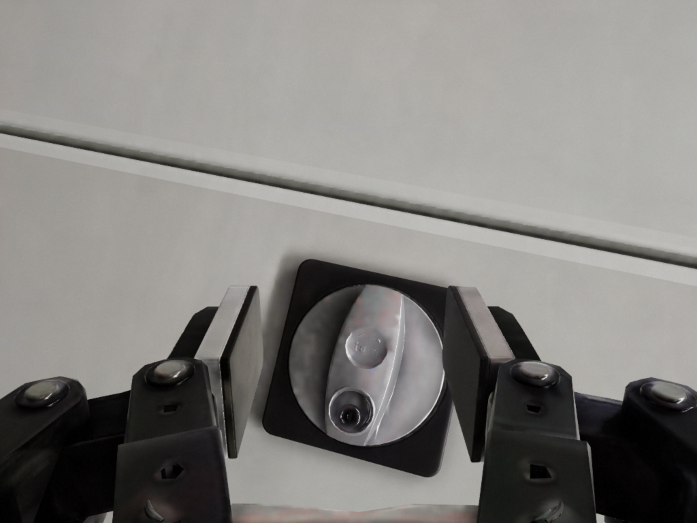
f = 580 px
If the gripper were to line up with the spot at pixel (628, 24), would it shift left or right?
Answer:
right
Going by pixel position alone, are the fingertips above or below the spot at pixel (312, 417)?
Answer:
above
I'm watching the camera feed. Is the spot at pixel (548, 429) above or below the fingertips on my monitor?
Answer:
below
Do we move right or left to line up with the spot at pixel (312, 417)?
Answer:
left
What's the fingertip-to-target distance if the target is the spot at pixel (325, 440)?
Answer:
approximately 149 mm
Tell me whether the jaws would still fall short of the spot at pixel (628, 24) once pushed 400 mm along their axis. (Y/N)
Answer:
N
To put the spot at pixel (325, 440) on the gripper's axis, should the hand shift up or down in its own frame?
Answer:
down
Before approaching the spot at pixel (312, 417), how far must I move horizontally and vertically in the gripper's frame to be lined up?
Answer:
left 17 mm, then down 101 mm
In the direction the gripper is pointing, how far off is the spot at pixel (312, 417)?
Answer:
approximately 103 mm
